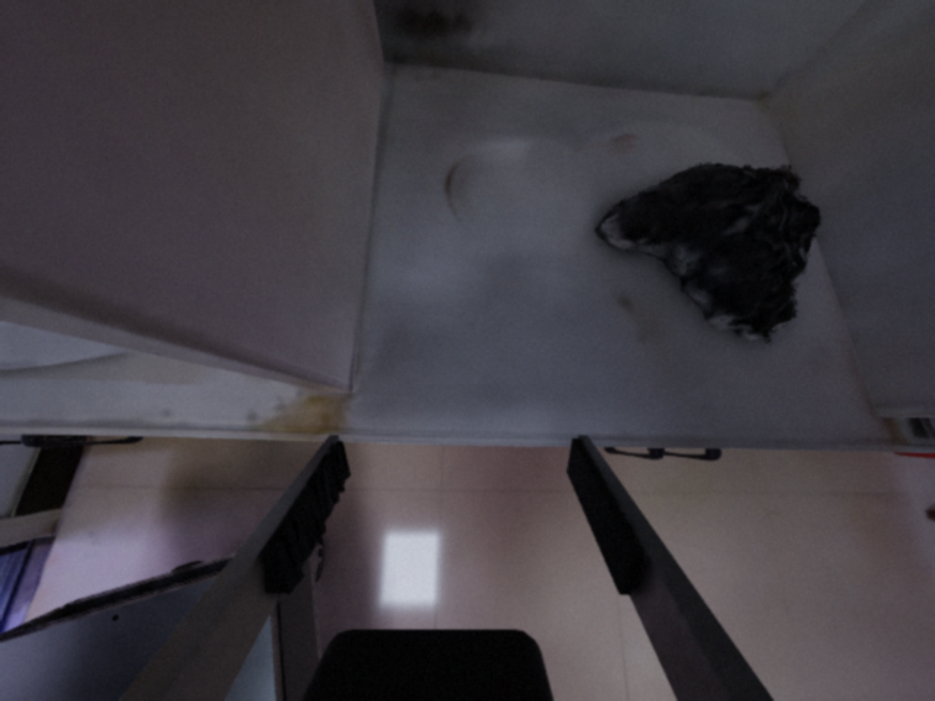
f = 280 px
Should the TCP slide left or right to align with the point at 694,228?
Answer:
right
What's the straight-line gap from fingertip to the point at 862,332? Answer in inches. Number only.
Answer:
11.1
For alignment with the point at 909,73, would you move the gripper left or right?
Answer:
right
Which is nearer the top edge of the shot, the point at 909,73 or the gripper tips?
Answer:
The point at 909,73
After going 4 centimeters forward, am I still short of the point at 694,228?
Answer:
Yes
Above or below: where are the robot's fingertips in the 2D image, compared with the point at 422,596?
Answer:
Above
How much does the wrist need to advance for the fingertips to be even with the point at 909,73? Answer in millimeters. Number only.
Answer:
125
